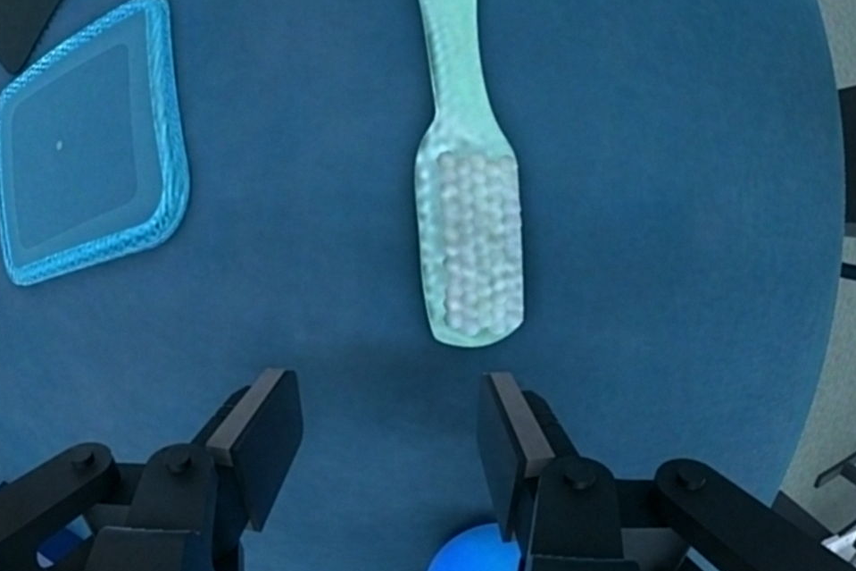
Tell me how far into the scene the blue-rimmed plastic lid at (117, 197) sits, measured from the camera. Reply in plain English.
About 13 centimetres.

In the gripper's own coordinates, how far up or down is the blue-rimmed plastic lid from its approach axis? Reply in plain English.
Go 6 centimetres up.

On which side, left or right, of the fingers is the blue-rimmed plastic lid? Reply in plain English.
Left, I think.

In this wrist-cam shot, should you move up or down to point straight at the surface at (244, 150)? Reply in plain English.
Go up.

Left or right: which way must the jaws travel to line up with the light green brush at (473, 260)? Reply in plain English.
Right, no doubt.

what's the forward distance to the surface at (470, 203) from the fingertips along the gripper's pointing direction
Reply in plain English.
Approx. 4 centimetres.

